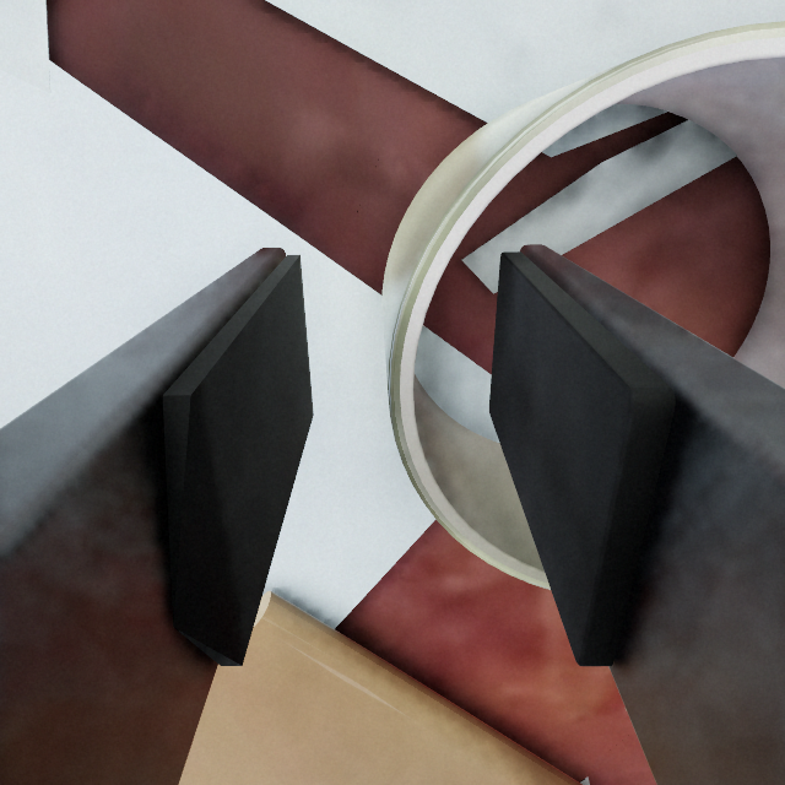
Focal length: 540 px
Query: how much the gripper must go left-right, up-down and front-back for touching the paper strip?
Result: 45 mm right, 21 mm up and 33 mm forward
Query: the point at (521,212) less than 100 mm from the end effector fingertips
Result: yep
Query: TCP to the point at (328,421), side/vertical/depth components?
Result: 18 mm left, 34 mm down and 33 mm forward
Query: what correction lines the end effector up with the point at (202,147)? horizontal and vertical
Result: 41 mm left and 28 mm up
